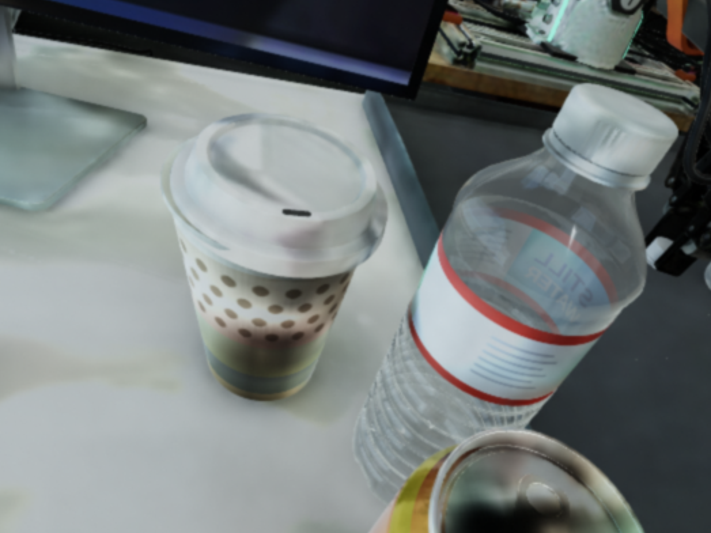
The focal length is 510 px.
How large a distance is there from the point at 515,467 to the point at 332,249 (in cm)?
9.2

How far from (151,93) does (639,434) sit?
0.467 meters

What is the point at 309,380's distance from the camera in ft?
0.913

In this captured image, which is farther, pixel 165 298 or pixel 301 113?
pixel 301 113

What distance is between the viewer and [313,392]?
0.897ft

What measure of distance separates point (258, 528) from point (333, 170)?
153 millimetres

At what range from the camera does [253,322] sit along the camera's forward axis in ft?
0.678

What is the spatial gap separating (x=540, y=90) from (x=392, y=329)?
65.5 cm

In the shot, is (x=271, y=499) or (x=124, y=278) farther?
(x=124, y=278)

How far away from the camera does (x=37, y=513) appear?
20.5 centimetres

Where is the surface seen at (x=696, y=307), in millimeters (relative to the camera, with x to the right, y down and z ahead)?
(284, 34, 414)

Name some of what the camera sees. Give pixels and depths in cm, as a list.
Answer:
- disposable coffee cup [252, 359]: 22.9 cm
- clear plastic bottle [578, 242]: 13.5 cm

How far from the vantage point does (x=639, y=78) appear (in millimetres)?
847

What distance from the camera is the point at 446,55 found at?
0.779 meters

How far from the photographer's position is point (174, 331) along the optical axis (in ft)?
0.921

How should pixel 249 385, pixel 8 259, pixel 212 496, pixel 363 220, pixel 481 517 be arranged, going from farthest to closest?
pixel 8 259 → pixel 249 385 → pixel 212 496 → pixel 363 220 → pixel 481 517

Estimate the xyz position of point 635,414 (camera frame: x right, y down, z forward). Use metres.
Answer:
(0.173, 0.091, 0.312)

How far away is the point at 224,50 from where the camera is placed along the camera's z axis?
0.300 m
